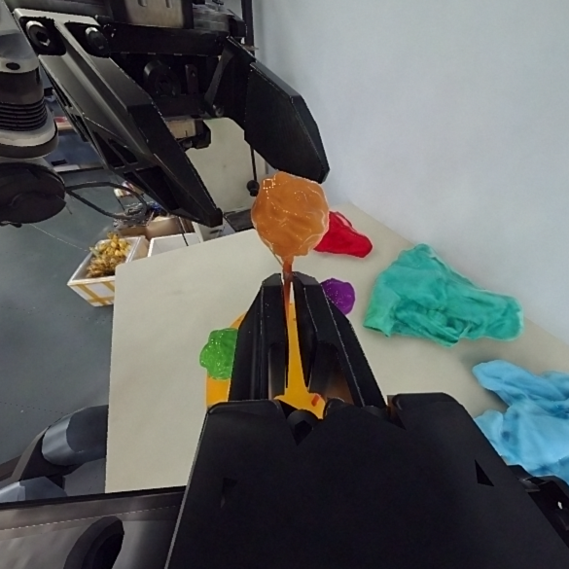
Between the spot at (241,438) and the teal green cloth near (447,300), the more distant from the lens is the teal green cloth near (447,300).
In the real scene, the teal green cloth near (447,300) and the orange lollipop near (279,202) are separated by 49.6cm, point to point.
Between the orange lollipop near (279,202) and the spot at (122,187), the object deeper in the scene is the spot at (122,187).
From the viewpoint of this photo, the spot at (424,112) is 50.4cm away.
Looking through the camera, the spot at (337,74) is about 67.3cm away.
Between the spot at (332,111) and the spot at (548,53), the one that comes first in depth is the spot at (548,53).
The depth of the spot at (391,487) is 2.0cm.
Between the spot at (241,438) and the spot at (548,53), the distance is 66.8cm.
